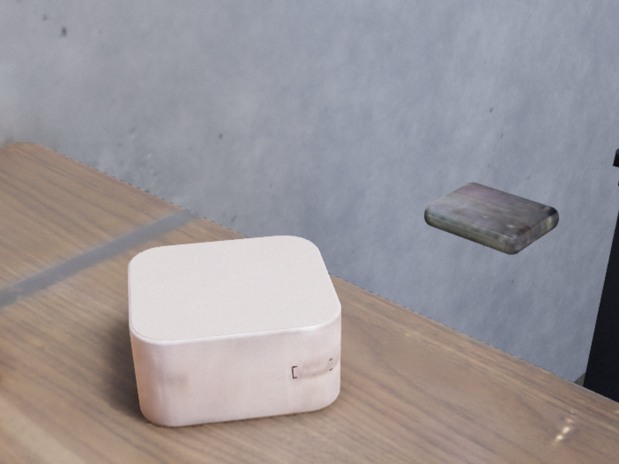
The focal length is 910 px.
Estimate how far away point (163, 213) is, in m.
0.65
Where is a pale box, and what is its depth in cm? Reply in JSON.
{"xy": [199, 368], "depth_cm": 43.1}
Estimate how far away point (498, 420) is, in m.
0.45
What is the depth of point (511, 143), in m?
1.36
